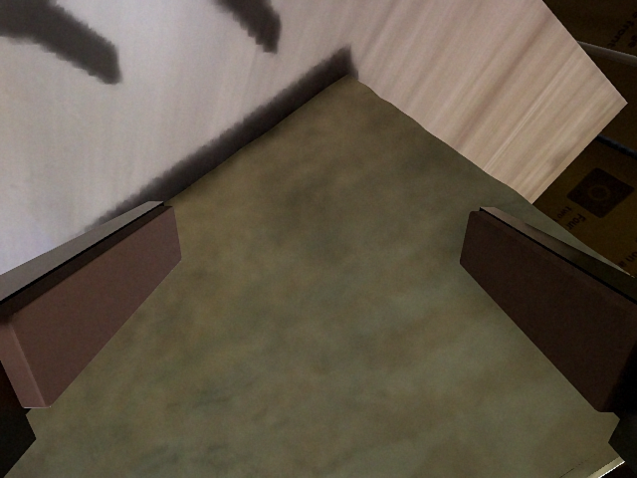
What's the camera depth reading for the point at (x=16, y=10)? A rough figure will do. 11 cm
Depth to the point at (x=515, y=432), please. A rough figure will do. 8 cm
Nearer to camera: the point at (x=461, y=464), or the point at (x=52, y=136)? the point at (x=461, y=464)
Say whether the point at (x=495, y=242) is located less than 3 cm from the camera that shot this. no
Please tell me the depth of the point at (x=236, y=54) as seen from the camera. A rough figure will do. 15 cm
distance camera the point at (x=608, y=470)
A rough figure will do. 7 cm
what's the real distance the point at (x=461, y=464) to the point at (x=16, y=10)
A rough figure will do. 20 cm
